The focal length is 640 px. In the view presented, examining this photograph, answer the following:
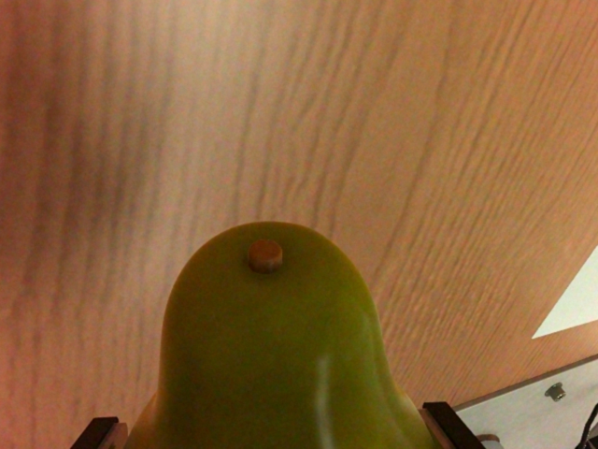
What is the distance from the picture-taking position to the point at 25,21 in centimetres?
13.5

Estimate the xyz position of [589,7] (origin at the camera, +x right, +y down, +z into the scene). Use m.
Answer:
(0.095, -0.071, 0.211)

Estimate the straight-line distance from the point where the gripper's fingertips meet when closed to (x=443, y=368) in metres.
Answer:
0.224

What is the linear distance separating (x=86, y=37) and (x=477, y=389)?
0.336 m

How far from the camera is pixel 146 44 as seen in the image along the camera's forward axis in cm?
15.1

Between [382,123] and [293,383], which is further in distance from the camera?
[382,123]

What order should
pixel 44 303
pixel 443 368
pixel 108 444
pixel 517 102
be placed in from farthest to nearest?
pixel 443 368, pixel 517 102, pixel 44 303, pixel 108 444

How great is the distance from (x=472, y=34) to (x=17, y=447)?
21.0 cm

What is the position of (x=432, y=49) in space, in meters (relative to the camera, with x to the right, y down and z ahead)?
(0.040, -0.052, 0.193)

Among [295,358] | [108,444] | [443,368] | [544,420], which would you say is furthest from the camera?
[544,420]

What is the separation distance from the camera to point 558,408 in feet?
1.619

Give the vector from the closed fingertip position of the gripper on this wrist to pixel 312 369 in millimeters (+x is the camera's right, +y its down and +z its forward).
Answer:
(8, -37, -64)

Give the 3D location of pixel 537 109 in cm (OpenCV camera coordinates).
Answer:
(8.7, -4.2, 23.6)

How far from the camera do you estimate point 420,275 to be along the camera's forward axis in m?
0.278

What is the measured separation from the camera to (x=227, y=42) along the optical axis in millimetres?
160

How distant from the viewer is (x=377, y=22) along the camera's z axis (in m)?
0.177

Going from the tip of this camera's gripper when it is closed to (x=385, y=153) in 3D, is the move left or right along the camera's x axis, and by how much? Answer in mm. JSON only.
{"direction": "right", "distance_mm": 35}

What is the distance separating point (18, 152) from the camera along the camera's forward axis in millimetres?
154

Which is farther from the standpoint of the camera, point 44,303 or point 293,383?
point 44,303

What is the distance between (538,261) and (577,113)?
0.094m

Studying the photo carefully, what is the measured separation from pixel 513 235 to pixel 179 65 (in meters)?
0.188

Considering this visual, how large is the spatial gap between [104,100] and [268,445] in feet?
0.326

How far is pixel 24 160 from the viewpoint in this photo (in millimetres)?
156

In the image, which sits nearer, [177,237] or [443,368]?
[177,237]

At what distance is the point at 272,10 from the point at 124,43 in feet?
0.122

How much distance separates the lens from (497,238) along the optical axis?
0.286m

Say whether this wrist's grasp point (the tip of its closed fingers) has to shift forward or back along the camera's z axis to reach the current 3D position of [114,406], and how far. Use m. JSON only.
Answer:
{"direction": "forward", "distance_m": 0.092}
